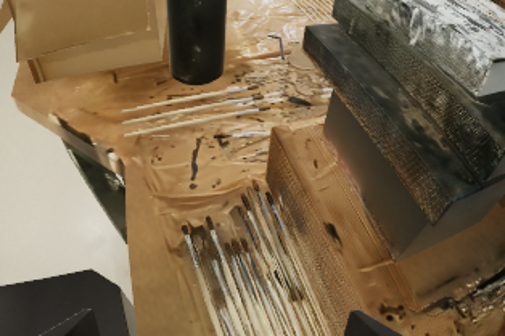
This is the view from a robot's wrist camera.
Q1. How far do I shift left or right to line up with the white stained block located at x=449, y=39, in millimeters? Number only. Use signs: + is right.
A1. +108

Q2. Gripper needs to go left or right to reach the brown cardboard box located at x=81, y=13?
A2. left

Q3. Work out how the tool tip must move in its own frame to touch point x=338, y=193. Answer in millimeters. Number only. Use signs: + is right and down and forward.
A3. +88, +23, +159

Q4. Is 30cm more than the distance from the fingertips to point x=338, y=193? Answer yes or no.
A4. yes

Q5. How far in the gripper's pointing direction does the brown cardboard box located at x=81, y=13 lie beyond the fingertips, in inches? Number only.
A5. 13.3

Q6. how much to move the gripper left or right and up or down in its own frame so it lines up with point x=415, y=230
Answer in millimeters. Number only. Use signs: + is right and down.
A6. +116, +19

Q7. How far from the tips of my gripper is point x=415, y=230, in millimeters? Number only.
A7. 147

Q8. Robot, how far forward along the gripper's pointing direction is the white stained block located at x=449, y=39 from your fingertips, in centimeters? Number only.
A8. 6.9

